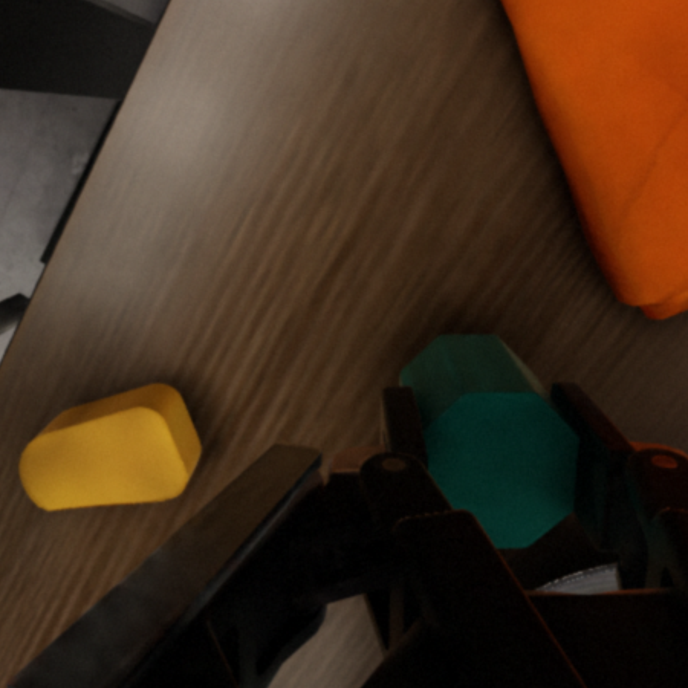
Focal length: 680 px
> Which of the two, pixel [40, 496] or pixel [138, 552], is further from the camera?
Farther: pixel [138, 552]
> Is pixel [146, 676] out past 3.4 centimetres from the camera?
yes
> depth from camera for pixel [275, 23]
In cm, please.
I'd say 17 centimetres.
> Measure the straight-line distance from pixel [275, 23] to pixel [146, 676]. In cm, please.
Close to 15 centimetres.
